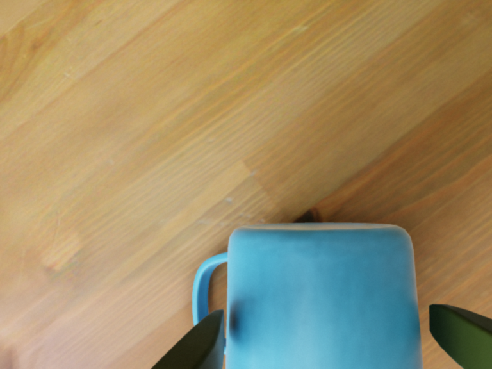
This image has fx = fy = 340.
Prompt: Tell me how to nudge the arm so it's aiming right at the spot at pixel [184, 1]. [millimeters]
Response: left: 69 millimeters, up: 161 millimeters

Prompt: How far in front of the tool tip does the spot at pixel [160, 6] sit along the gripper's axis, ignoring sideways offset (millimeters)?
Response: 59 millimeters

Prompt: What two moves in the plane normal to the approach direction would put the TCP in line with the spot at pixel [160, 6] (millimeters)?
Response: left: 83 millimeters, up: 159 millimeters

